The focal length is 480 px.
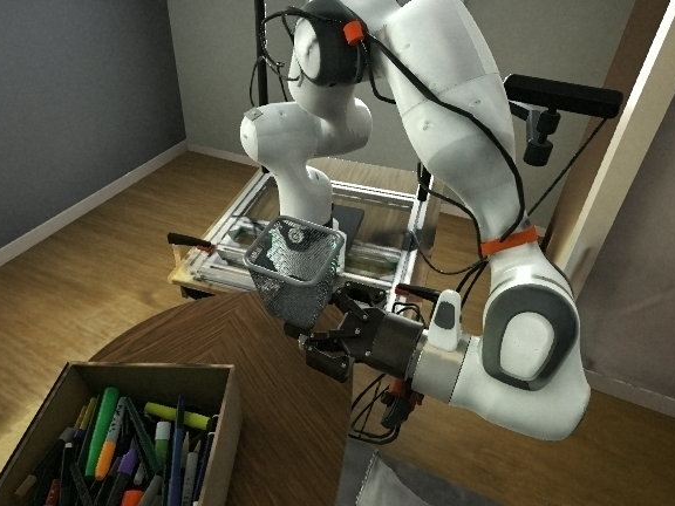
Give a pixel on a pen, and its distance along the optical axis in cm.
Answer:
[172, 484], 47.6 cm

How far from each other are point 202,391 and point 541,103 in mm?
668

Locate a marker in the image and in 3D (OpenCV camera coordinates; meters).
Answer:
(108, 449), at (-0.248, 0.212, 0.499)

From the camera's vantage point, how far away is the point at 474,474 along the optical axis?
1665 mm

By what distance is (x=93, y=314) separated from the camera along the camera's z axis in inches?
84.44

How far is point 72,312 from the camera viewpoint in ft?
7.047

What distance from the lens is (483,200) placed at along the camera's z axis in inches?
23.40

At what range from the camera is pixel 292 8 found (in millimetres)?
491

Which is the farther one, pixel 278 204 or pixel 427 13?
pixel 278 204

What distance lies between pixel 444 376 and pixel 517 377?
77 millimetres

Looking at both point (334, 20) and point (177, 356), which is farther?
point (177, 356)

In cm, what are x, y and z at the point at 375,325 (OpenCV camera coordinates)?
(4.8, 9.3, 61.8)

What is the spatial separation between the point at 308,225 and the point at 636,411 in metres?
1.905

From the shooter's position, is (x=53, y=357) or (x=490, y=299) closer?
(x=490, y=299)

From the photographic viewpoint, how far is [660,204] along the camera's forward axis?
152.5 centimetres

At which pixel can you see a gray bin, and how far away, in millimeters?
(305, 286), 522 millimeters

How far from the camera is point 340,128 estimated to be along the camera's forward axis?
83.5 cm

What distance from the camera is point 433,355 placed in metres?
0.553

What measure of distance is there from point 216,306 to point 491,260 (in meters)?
0.436

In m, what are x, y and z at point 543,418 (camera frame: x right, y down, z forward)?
(0.217, 0.175, 0.519)
